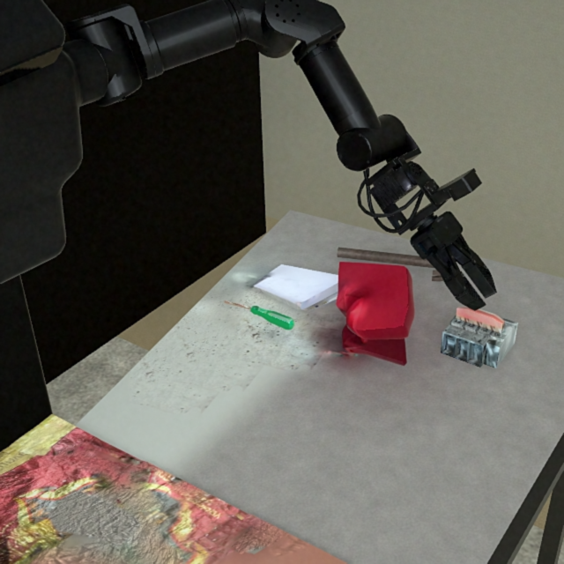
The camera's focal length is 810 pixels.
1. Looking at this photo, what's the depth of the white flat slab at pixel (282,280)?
1.67 metres.
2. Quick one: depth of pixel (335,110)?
1.40 metres.
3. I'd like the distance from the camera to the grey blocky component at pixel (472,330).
1.44 metres.
